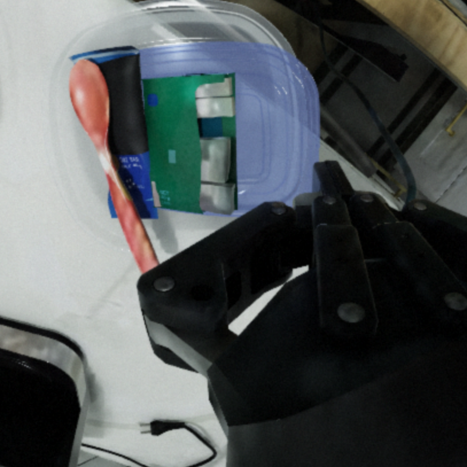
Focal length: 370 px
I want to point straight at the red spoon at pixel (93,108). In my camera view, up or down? Up
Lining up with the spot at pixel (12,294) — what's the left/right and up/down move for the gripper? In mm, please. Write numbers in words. Two hundred eighty-seven millimetres to the left; one hundred seventy-one millimetres down
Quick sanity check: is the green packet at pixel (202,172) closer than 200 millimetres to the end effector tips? Yes
